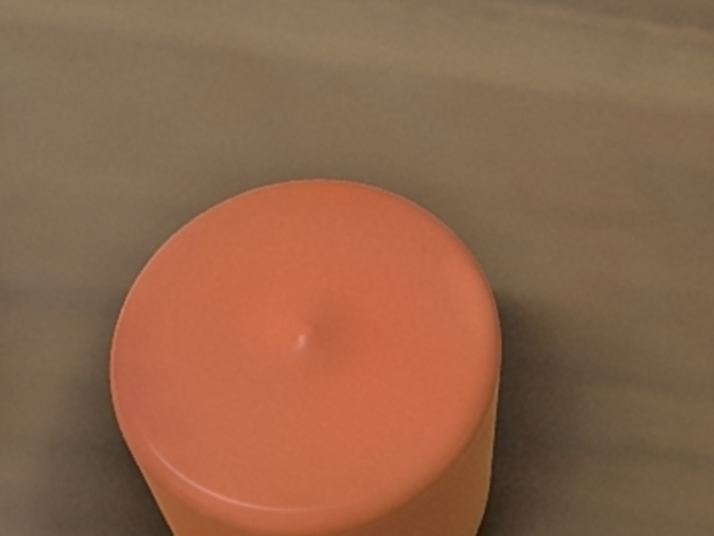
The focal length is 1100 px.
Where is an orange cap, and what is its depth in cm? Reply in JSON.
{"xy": [340, 320], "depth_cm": 7.6}
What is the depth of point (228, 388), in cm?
7.2
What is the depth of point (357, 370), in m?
0.07
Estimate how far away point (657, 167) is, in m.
0.12
